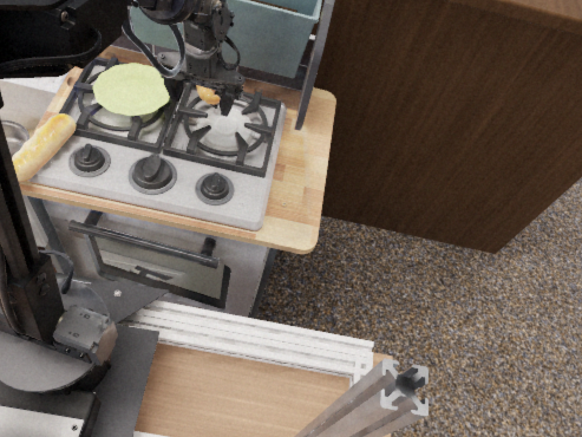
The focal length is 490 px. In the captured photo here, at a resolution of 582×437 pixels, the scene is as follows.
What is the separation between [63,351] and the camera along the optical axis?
1.303 feet

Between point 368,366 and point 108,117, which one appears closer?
point 368,366

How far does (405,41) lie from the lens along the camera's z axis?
831 millimetres

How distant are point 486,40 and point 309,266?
2.086 feet

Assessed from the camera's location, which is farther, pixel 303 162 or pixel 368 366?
pixel 303 162

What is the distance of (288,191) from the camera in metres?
0.662

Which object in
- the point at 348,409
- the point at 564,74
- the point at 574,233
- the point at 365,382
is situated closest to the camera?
the point at 365,382

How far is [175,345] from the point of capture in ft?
1.728

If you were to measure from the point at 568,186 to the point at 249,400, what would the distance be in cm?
88.5

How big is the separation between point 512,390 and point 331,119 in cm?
80.6

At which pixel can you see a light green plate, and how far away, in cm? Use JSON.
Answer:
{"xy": [121, 82], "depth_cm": 66.9}

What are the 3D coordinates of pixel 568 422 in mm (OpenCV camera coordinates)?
(631, 463, 1116)

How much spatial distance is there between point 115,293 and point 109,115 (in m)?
0.265

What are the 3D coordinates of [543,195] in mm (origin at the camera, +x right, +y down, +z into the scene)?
(565, -51, 1102)

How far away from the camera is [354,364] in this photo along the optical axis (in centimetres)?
53.4

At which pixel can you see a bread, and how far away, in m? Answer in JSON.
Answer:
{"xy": [59, 126], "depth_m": 0.603}

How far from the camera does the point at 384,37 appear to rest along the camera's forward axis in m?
0.830

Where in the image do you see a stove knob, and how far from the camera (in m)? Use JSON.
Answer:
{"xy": [145, 177], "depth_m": 0.596}

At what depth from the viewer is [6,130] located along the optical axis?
26.69 inches

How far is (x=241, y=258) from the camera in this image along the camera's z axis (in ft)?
2.227
